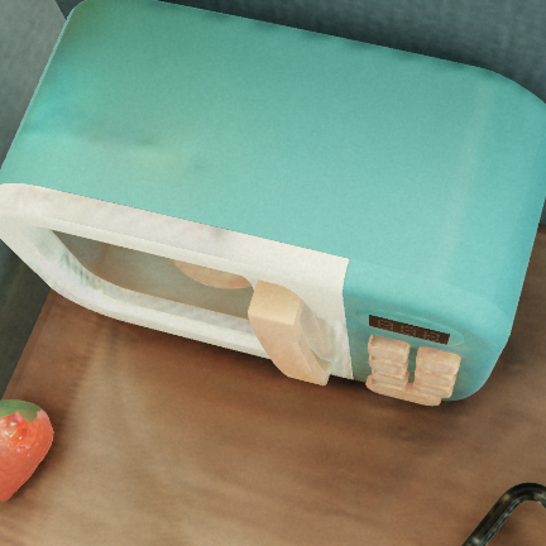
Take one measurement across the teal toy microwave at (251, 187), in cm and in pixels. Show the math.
Real size ~ 20.6 cm
Opposite edges: (19, 127), (529, 259)
Apparent size = sqrt((529 - 19)**2 + (259 - 127)**2) = 527 px
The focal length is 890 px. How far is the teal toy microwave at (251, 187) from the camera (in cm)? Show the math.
Depth = focal length * real size / apparent size = 890 * 20.6 / 527 = 34.8 cm
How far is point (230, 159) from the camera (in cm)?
33.7
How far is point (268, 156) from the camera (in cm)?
33.7
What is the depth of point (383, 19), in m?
0.361
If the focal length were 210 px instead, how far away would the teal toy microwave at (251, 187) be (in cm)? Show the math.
Depth = focal length * real size / apparent size = 210 * 20.6 / 527 = 8.2 cm
